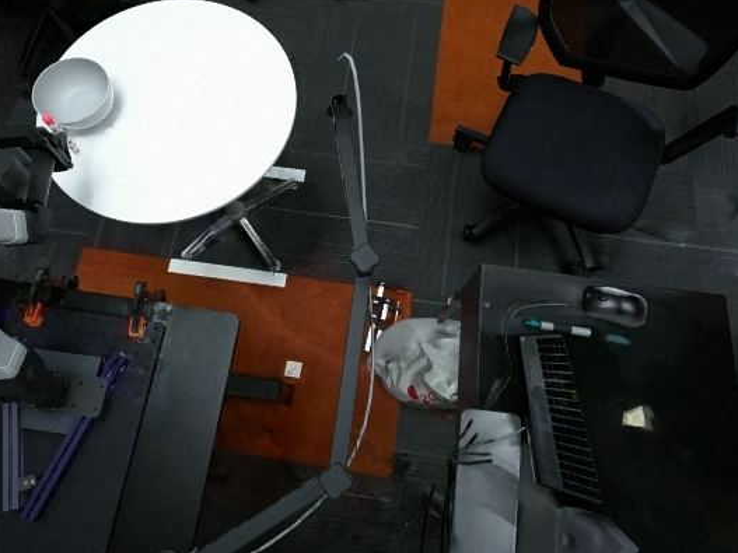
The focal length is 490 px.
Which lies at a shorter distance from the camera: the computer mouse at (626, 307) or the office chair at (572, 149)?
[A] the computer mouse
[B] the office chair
[A] the computer mouse
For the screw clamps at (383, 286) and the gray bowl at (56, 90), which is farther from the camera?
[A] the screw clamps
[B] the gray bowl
[A] the screw clamps
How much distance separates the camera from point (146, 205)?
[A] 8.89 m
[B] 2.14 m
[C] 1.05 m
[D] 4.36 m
[C] 1.05 m
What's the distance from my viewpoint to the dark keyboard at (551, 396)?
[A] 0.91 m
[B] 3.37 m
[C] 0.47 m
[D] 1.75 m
[A] 0.91 m
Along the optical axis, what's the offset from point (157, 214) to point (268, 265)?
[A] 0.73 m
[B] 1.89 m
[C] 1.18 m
[A] 0.73 m
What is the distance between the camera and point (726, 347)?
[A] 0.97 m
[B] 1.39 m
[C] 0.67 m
[A] 0.97 m
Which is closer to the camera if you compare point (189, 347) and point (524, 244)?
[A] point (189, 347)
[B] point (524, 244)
[A] point (189, 347)
